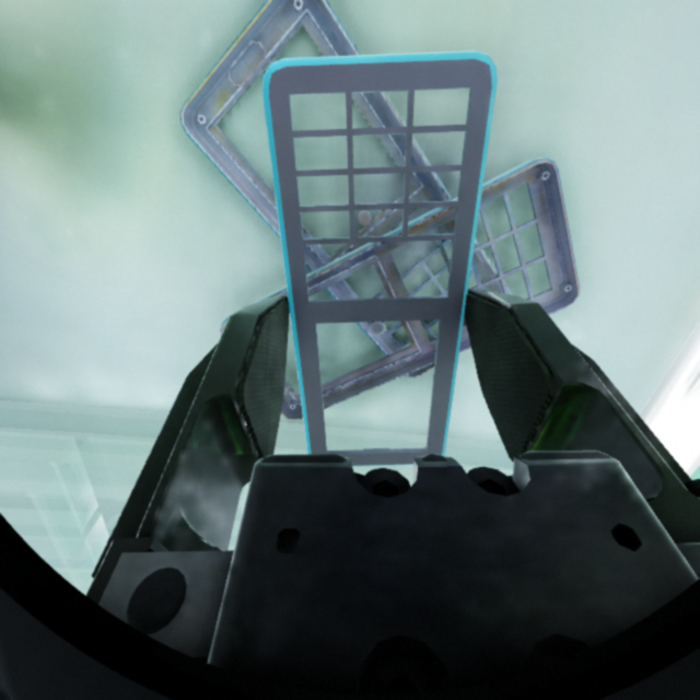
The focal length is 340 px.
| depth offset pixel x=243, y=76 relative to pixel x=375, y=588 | 8 cm |
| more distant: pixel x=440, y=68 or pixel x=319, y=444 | pixel x=319, y=444 |
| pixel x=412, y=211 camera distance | 13 cm |
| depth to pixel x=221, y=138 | 11 cm |
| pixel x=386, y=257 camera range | 13 cm |
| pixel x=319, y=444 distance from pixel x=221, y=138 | 11 cm |
